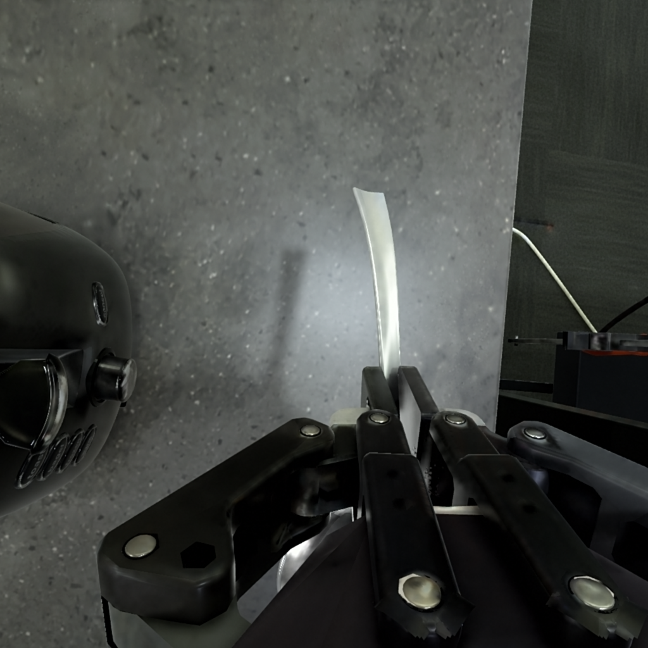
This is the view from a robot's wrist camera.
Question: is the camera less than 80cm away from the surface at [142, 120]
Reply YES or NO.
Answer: YES

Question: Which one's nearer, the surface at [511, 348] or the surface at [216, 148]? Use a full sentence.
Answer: Looking at the surface at [511, 348] and the surface at [216, 148], the camera sits closer to the surface at [216, 148].

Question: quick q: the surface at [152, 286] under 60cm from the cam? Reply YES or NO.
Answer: YES

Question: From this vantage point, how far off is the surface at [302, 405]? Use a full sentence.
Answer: The distance from the camera to the surface at [302, 405] comes out to 31.4cm.

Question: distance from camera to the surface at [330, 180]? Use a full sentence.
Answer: Relative to the camera, the surface at [330, 180] sits at a depth of 32.1cm.

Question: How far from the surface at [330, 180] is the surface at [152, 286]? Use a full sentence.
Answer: A straight line from the surface at [152, 286] to the surface at [330, 180] would be 13.8cm long.

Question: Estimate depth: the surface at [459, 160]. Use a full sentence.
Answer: Relative to the camera, the surface at [459, 160] sits at a depth of 33.6cm.

